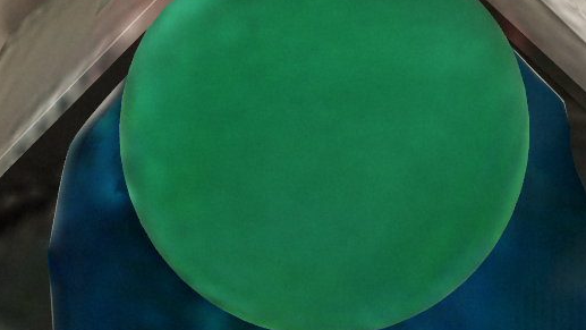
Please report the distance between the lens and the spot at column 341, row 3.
Approx. 168 mm
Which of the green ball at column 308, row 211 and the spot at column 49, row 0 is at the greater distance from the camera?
The spot at column 49, row 0
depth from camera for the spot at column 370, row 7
Approx. 168 mm
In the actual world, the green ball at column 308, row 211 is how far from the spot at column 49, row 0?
Approx. 122 mm
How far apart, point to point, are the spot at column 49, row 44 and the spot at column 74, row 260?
Approx. 48 mm
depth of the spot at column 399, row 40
Approx. 167 mm
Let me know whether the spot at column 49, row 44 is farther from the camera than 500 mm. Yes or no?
No
